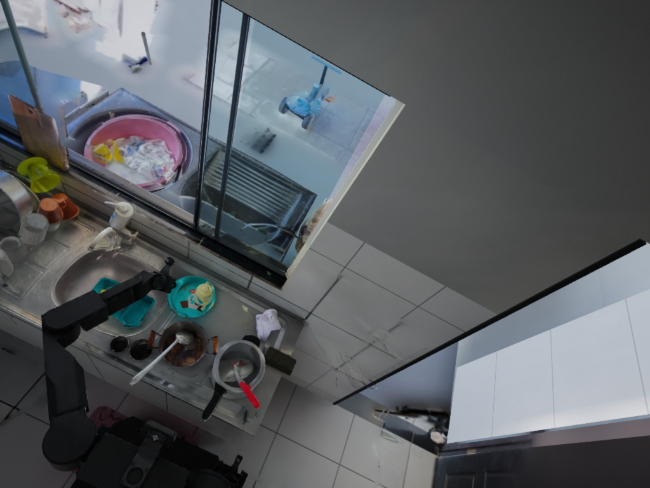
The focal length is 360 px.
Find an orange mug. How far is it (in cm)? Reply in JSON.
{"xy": [53, 217], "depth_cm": 140.4}
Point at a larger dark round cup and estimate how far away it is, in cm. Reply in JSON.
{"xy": [137, 352], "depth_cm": 142.3}
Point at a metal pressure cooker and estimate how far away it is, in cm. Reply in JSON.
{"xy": [233, 389], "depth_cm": 132.0}
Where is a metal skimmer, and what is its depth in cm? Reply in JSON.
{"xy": [183, 337], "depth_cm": 147.9}
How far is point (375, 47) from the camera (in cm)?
72.1
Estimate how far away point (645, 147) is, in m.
0.681
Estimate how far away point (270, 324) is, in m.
1.589
